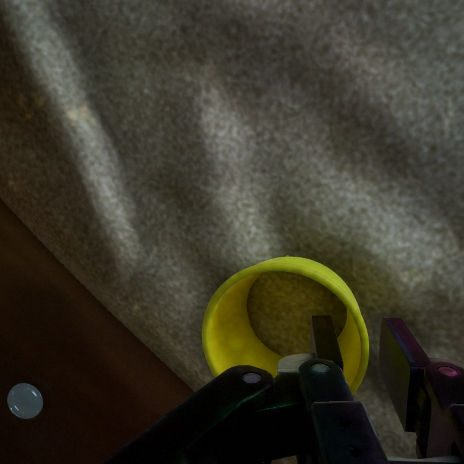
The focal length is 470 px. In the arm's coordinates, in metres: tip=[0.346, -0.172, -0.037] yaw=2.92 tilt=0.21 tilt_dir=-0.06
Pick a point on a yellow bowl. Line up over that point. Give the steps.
Yellow bowl: at (239, 345)
Where the gripper would land: (355, 334)
Error right in the image ≈ -0.046 m
Error up in the image ≈ -0.011 m
Image right, in the arm's axes = (cos(yaw), sin(yaw)) = (cos(2.92), sin(2.92)) = (-0.976, 0.220)
Image up, in the arm's axes = (-sin(yaw), cos(yaw)) = (-0.220, -0.976)
Move = error right × image right + error up × image up = -0.046 × (-0.976, 0.220) + (-0.011) × (-0.220, -0.976) = (0.047, 0.001) m
New position = tip + move = (0.346, -0.172) + (0.047, 0.001) = (0.393, -0.171) m
Length of the move = √(0.047² + 0.001²) = 0.047 m
Lined up already (within 0.02 m)? 0.047 ≥ 0.02, so no
